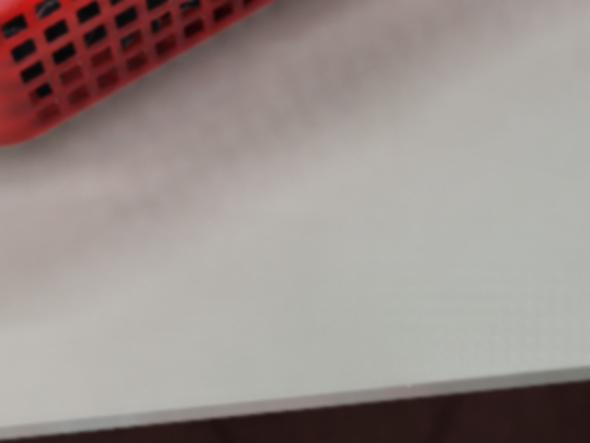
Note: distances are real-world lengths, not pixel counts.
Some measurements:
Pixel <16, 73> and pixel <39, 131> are 4cm apart.
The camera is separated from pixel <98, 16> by 38cm.
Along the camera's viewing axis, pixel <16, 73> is 38cm out.
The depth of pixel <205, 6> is 41cm.
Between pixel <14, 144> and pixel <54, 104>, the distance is 2cm.
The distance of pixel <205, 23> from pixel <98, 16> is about 5cm.
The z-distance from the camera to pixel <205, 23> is 42cm.
